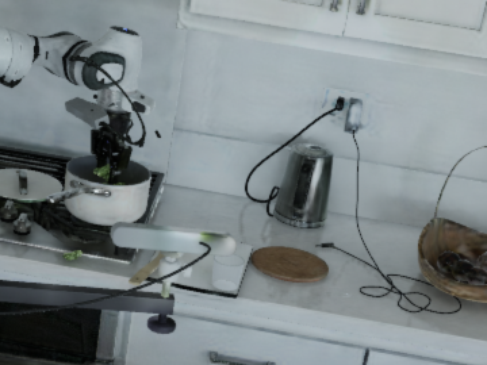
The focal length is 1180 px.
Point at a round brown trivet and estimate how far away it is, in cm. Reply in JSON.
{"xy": [309, 265], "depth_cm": 277.3}
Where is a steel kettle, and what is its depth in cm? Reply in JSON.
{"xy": [305, 175], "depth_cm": 290.3}
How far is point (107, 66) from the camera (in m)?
2.54
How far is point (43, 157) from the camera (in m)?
3.13
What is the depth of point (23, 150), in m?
3.15
